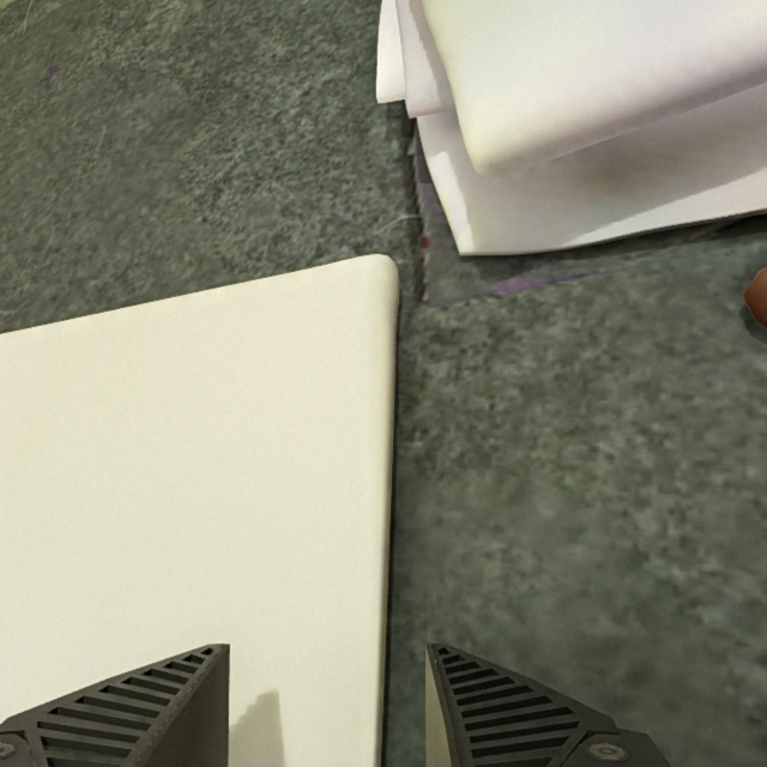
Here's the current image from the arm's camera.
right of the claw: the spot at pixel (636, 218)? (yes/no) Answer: Yes.
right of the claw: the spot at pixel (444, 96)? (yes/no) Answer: Yes.
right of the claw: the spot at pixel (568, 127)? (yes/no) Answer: Yes.
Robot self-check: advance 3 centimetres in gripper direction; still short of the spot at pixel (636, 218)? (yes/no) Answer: Yes.
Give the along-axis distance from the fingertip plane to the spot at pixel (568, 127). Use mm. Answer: 14 millimetres.
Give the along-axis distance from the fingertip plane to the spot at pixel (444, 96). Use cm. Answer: 5.4 centimetres.
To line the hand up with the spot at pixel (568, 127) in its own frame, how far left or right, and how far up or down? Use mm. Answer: 55 millimetres to the right, then 127 millimetres up.
